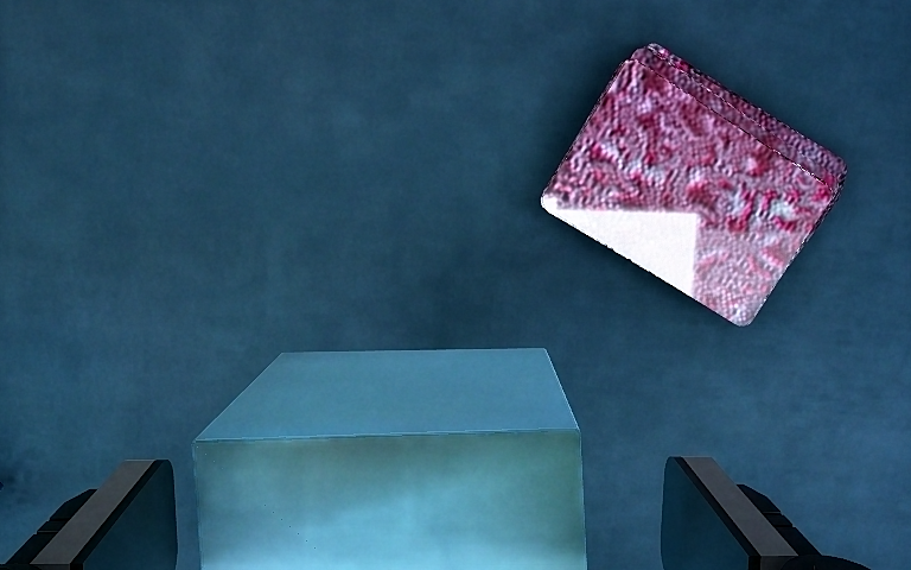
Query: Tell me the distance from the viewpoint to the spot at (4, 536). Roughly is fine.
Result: 32 cm
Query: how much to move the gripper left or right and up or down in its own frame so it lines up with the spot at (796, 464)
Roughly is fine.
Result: Right: 15 cm; down: 6 cm
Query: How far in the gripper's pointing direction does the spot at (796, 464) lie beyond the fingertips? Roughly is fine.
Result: 16 cm
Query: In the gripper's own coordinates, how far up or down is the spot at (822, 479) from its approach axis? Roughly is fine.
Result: Down: 7 cm
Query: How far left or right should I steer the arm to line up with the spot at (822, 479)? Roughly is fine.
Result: Right: 16 cm
